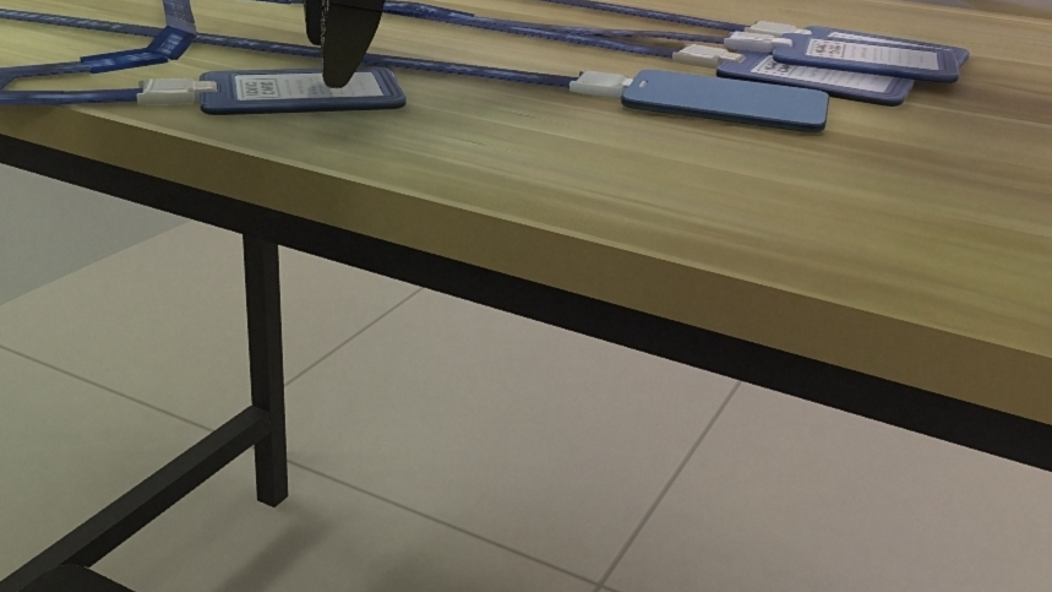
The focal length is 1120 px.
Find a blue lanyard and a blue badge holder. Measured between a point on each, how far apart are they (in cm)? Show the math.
Blue lanyard: at (429, 64), depth ~ 67.9 cm
Blue badge holder: at (380, 83), depth ~ 63.1 cm
Difference across the image ~ 3.2 cm
Depth difference = 67.9 - 63.1 = 4.8 cm
Straight-line distance = sqrt(difference across the image**2 + depth difference**2) = sqrt(3.2**2 + 4.8**2) = 5.8 cm
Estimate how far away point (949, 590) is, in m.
1.365
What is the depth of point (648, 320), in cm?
49.1
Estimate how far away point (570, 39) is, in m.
0.746
